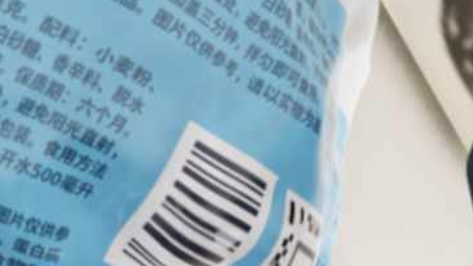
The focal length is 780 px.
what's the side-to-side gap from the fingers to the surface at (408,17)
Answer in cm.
From here, 6.4 centimetres right.
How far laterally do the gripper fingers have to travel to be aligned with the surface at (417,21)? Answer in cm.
Probably 6.5 centimetres right.
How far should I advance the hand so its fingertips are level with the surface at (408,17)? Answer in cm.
7.6 centimetres ahead.
